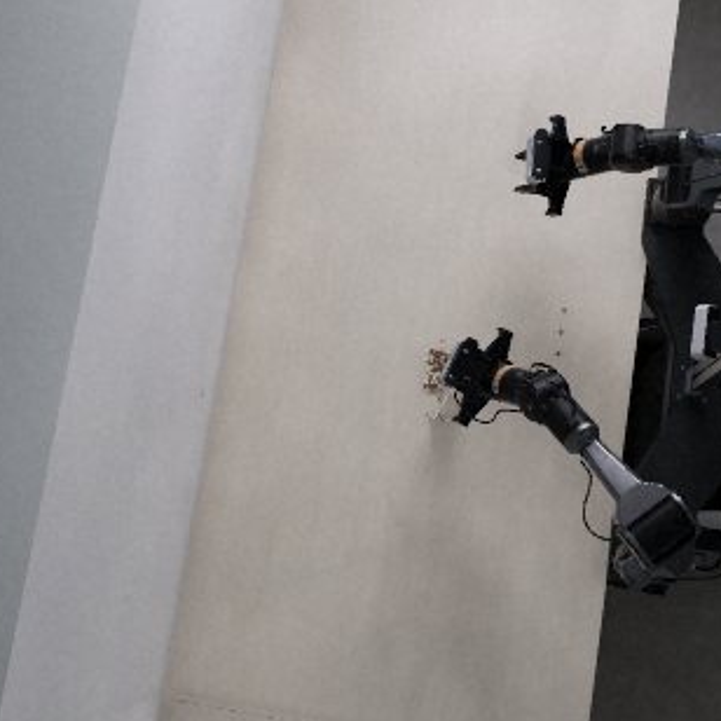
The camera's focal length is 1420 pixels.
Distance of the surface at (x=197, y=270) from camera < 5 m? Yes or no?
yes
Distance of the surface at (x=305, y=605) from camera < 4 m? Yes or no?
yes
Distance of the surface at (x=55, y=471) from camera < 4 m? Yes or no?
yes
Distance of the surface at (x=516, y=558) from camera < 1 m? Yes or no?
no
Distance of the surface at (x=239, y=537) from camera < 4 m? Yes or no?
yes
